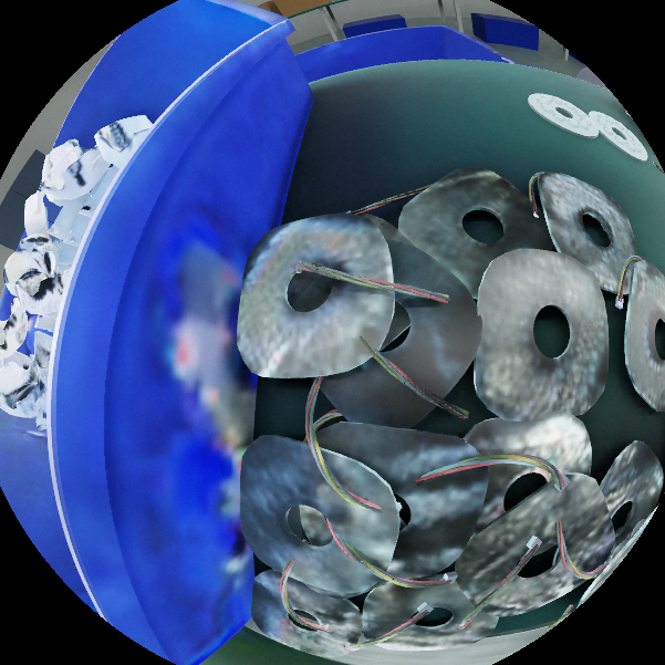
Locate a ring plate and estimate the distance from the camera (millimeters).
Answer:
(330, 351), 74 millimeters

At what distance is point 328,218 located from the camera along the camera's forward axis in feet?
0.280

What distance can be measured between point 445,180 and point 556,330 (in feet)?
0.247

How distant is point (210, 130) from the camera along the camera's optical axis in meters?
0.064

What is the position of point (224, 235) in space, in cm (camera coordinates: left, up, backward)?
(3.9, 3.5, -8.1)

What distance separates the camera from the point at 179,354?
0.064 m

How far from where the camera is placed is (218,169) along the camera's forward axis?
2.86 inches

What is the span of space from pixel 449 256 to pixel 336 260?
4.1cm

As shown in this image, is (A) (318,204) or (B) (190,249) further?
(A) (318,204)

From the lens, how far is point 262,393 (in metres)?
0.104

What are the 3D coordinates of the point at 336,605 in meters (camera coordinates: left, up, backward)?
(-0.002, -0.116, -0.062)

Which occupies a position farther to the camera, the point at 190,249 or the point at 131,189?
the point at 190,249

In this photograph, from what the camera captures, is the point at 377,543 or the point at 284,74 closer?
the point at 377,543

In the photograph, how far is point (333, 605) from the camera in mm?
62

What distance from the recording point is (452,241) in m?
0.082

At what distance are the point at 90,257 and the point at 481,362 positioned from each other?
0.101 metres

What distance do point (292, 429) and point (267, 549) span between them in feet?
0.166

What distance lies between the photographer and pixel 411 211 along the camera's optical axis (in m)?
0.090
